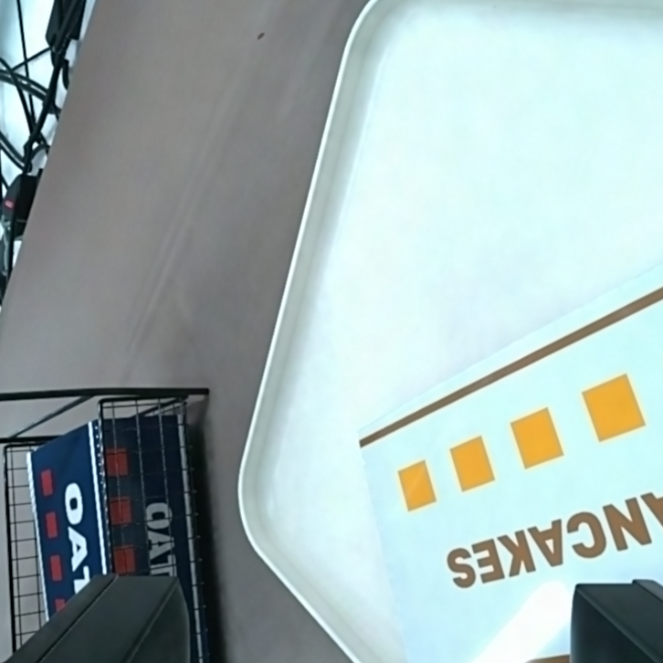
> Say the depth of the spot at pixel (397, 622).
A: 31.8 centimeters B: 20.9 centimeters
A: 31.8 centimeters
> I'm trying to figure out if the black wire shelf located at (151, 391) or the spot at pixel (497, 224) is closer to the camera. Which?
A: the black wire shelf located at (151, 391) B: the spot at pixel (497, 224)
B: the spot at pixel (497, 224)
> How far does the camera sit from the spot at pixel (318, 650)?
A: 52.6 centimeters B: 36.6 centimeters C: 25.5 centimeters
B: 36.6 centimeters
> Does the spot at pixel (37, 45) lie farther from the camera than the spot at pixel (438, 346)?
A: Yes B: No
A: Yes
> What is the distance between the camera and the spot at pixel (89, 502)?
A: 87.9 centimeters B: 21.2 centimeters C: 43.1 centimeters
C: 43.1 centimeters
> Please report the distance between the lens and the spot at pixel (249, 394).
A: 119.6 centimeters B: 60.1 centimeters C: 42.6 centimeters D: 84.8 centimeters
C: 42.6 centimeters
